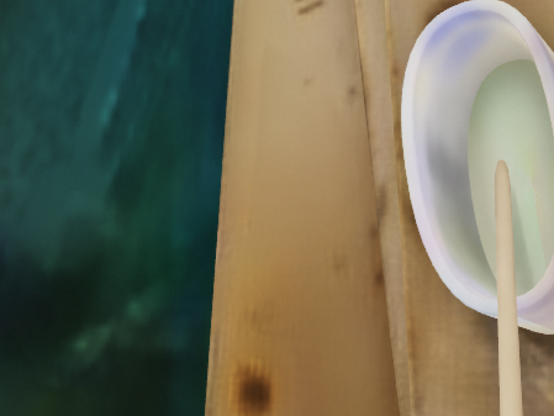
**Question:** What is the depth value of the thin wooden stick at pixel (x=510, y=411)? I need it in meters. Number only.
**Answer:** 0.102

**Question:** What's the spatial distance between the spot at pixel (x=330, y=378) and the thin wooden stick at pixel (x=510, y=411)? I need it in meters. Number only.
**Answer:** 0.079

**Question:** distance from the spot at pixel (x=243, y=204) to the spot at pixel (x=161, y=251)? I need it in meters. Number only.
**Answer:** 0.026

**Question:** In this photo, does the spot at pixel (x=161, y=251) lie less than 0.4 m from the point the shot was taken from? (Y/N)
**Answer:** Y

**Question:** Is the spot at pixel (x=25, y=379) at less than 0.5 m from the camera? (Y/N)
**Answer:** Y

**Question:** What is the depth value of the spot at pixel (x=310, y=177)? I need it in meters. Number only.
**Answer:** 0.190

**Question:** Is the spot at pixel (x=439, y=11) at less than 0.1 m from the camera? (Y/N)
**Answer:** N

